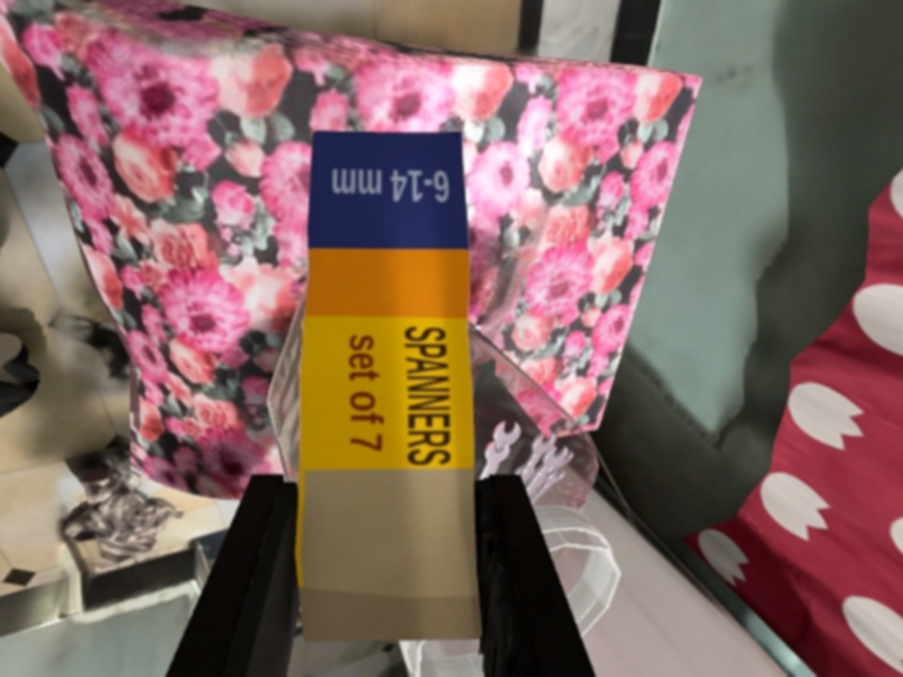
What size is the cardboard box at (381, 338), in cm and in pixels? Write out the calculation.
True size ≈ 10.8 cm
Opposite edges: (377, 131), (389, 640)
Size in pixels = √((389 - 377)² + (640 - 131)²) = 509 px
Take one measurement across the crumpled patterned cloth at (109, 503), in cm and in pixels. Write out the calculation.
True size ≈ 20.0 cm
Opposite edges: (64, 537), (139, 482)
Size in pixels = √((139 - 64)² + (537 - 482)²) = 93 px
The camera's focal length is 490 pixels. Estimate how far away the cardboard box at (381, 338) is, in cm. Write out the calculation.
Distance from the camera = focal length × true size / size in pixels = 490 × 10.8 / 509 = 10.4 cm
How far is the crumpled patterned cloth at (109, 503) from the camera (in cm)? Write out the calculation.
Distance from the camera = focal length × true size / size in pixels = 490 × 20.0 / 93 = 105.4 cm
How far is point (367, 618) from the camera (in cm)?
9.3
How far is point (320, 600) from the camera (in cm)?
9.4
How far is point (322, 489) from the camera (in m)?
0.100
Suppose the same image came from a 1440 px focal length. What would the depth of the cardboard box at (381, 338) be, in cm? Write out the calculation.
Distance from the camera = focal length × true size / size in pixels = 1440 × 10.8 / 509 = 30.6 cm
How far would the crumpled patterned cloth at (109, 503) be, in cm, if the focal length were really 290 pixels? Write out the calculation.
Distance from the camera = focal length × true size / size in pixels = 290 × 20.0 / 93 = 62.4 cm
